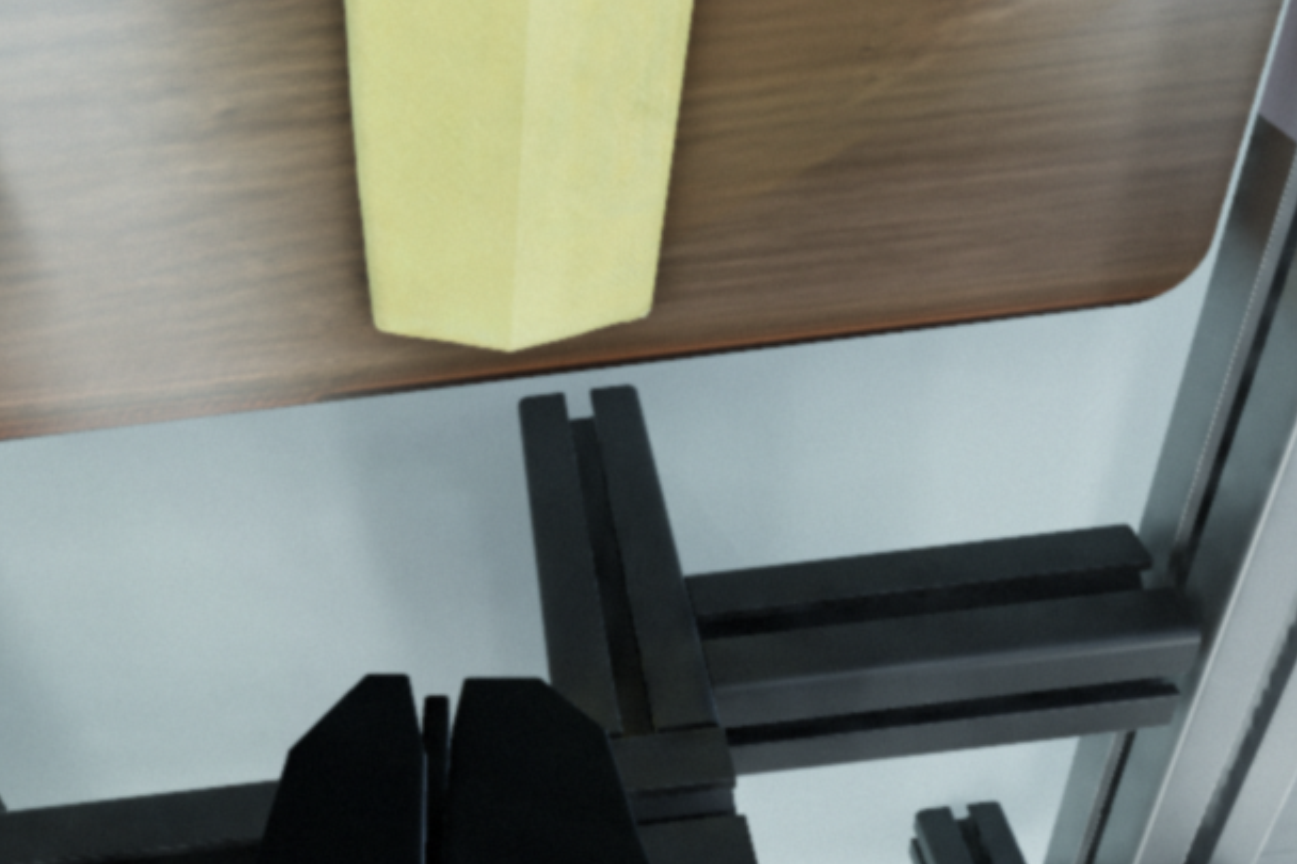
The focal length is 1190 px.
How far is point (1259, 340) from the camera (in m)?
0.272
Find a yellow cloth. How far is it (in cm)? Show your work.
Location: (498, 139)
Edge pixels: (347, 56), (680, 96)
Apparent span = sqrt((680 - 347)^2 + (96 - 56)^2) = 335 px
True span: about 6.4 cm
Depth = focal length * true span / apparent span = 1190 * 6.4 / 335 = 22.7 cm
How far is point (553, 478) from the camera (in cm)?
35.7
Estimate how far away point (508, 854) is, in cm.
8.3
